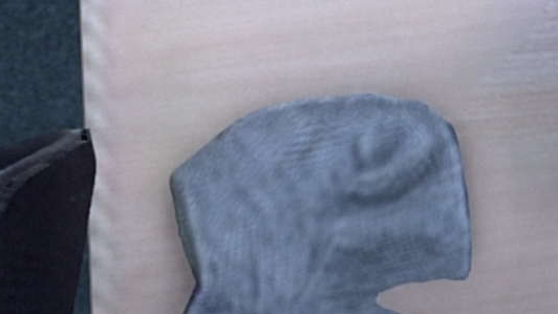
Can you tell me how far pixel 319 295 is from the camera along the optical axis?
0.172 metres

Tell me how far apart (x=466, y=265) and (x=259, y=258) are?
49 millimetres

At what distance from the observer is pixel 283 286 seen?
6.69 inches

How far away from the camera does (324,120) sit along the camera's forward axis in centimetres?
18.0

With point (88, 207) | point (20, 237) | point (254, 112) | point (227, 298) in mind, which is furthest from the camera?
point (254, 112)

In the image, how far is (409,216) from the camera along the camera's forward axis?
0.177 meters

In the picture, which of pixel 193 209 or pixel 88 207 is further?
pixel 193 209

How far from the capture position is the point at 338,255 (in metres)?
0.173

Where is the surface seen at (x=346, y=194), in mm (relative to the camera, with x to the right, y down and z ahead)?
(15, 9, 171)

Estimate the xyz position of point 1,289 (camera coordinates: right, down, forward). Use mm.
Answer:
(-26, 13, 73)

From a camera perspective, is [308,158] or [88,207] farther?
[308,158]

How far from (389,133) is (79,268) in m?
0.092

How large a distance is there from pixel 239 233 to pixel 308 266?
1.7cm

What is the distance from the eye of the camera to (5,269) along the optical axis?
0.074 metres

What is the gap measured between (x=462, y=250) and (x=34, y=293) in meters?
0.118

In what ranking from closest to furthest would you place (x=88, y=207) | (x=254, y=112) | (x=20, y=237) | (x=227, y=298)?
(x=20, y=237), (x=88, y=207), (x=227, y=298), (x=254, y=112)

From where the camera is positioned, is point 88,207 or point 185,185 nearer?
point 88,207

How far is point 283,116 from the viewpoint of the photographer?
18.5 centimetres

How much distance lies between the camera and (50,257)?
8.7 centimetres

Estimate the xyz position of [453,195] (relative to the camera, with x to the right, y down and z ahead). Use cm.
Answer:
(4.1, 0.9, 17.8)

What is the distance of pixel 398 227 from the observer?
0.575ft
